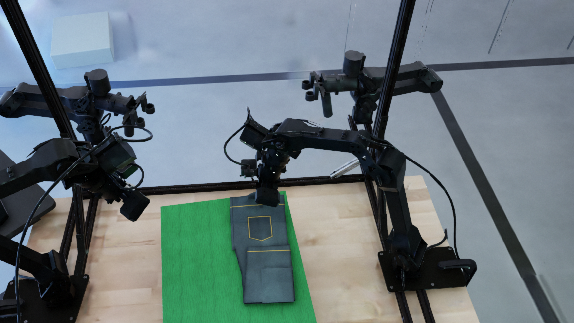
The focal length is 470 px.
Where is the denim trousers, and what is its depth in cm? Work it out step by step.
Location: (267, 228)
Endpoints: (234, 251), (289, 245)
Apparent size = √((289 - 234)² + (251 - 245)²) = 55 px
Real size ≈ 14.6 cm
Distance = focal length · real size / apparent size = 470 · 14.6 / 55 = 124.8 cm
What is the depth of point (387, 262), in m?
1.311
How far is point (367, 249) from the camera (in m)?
1.368
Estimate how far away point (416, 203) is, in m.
1.480
